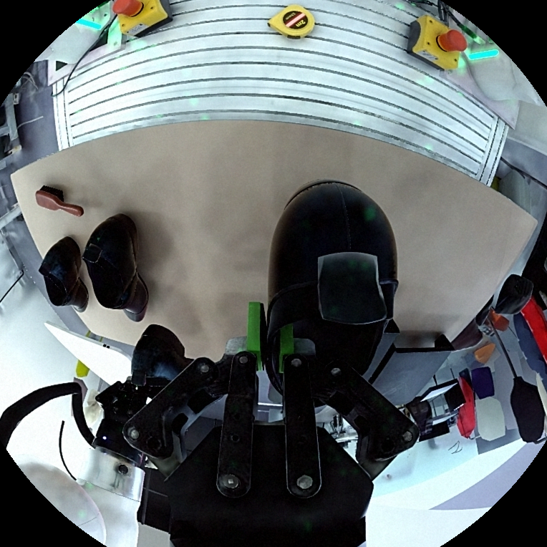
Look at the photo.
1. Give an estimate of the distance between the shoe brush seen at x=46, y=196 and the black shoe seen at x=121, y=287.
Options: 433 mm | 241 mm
241 mm
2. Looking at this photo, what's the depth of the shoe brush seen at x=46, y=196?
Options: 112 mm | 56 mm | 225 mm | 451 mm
225 mm
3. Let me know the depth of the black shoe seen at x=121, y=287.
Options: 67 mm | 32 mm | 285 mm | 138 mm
285 mm
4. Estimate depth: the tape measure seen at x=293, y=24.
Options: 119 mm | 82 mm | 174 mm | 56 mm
174 mm
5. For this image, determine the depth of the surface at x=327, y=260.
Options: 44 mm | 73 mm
73 mm
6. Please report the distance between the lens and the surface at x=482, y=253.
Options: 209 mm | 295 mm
295 mm
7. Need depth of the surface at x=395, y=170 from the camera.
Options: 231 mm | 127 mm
231 mm
